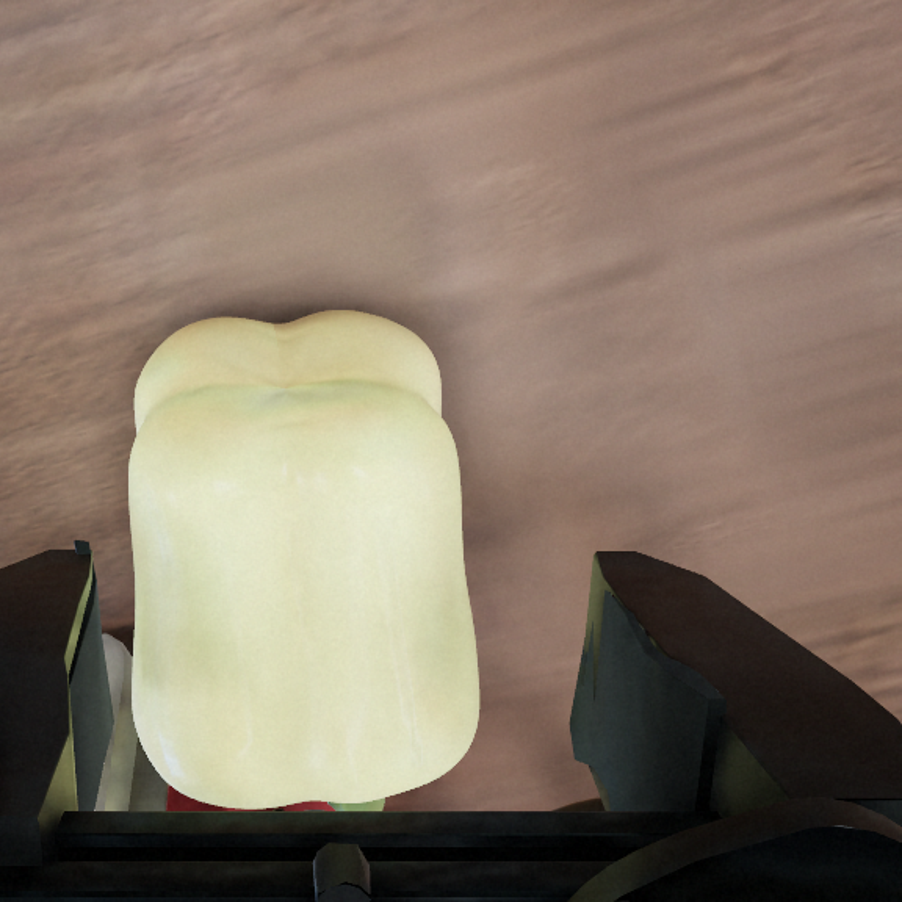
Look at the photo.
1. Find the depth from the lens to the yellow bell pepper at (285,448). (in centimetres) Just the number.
12.2
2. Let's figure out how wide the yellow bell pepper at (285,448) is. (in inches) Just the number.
1.5
